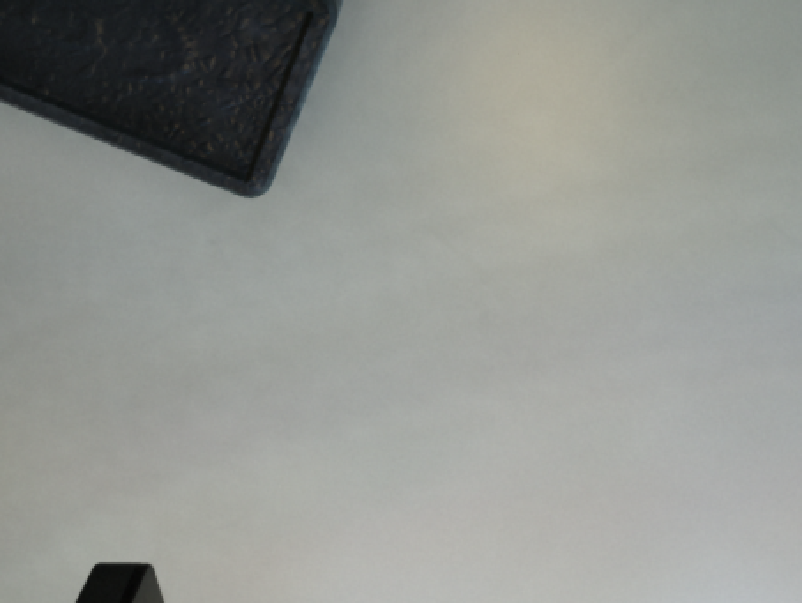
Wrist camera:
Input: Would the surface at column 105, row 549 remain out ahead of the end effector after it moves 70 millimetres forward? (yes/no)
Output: yes
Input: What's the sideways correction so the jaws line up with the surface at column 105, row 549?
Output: left by 138 millimetres
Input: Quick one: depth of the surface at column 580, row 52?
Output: 209 millimetres
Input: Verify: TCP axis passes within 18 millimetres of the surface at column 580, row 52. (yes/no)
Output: no
